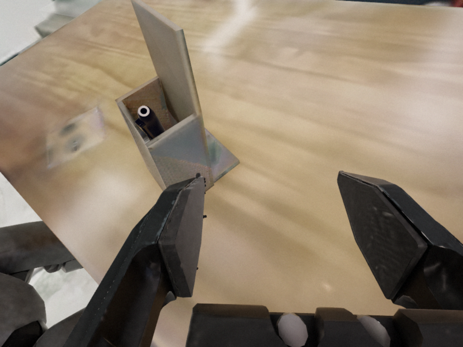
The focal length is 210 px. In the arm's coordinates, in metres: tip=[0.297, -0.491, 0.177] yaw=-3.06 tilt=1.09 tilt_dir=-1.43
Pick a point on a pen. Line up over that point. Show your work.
Pen: pixel (148, 120)
Spot straight below the gripper: (272, 234)
Error right in the picture: about -0.072 m
Error up in the picture: about 0.046 m
Picture right, in the arm's axes = (cos(yaw), sin(yaw)) = (cos(-3.06), sin(-3.06)) = (-0.997, -0.082)
Picture up, in the arm's axes = (-sin(yaw), cos(yaw)) = (0.082, -0.997)
Move = error right * picture right + error up * picture up = -0.072 * (-0.997, -0.082) + 0.046 * (0.082, -0.997) = (0.076, -0.040) m
Goal = tip + move = (0.297, -0.491) + (0.076, -0.040) = (0.373, -0.531) m
Length of the move = sqrt(0.076^2 + (-0.040)^2) = 0.086 m
Lined up to begin with (within 0.02 m)? 0.086 >= 0.02, so no
